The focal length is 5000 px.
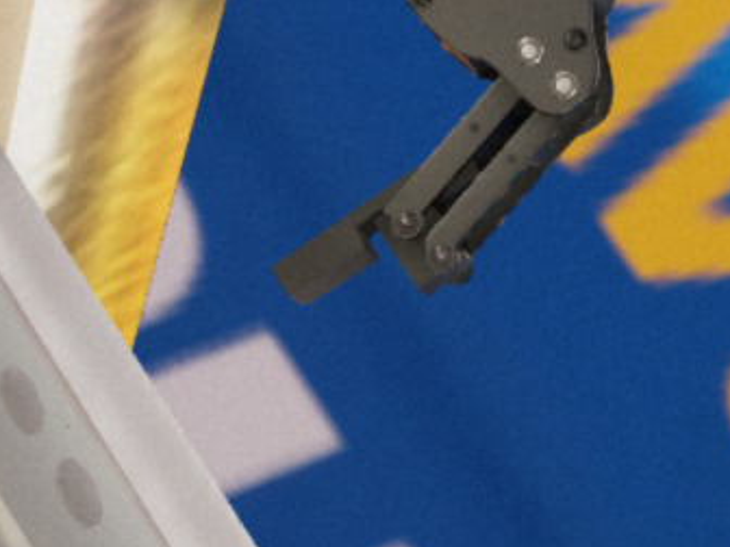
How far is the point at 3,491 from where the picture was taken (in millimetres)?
866

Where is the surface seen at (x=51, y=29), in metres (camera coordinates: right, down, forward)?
(-0.055, -0.042, 0.872)

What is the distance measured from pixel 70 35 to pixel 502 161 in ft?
0.56

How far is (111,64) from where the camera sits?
2.962ft

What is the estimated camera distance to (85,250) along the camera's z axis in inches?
38.69

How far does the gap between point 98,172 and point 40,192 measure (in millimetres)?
14

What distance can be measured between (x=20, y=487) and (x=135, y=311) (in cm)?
17.5

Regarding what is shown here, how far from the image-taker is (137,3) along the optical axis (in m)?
0.88

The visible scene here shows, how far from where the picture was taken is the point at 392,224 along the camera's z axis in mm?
1030

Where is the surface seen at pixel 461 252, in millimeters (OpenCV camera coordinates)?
(20, -4, 1030)

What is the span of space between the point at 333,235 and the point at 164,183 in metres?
0.07

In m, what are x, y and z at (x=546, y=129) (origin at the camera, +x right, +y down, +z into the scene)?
(0.037, -0.030, 1.027)

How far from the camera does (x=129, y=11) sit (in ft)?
2.90

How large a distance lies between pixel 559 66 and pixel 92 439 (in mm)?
216

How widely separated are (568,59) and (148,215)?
0.322 ft

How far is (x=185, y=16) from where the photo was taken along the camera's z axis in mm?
903

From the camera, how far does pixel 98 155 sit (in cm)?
94.0

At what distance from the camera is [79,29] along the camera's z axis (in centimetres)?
87.9
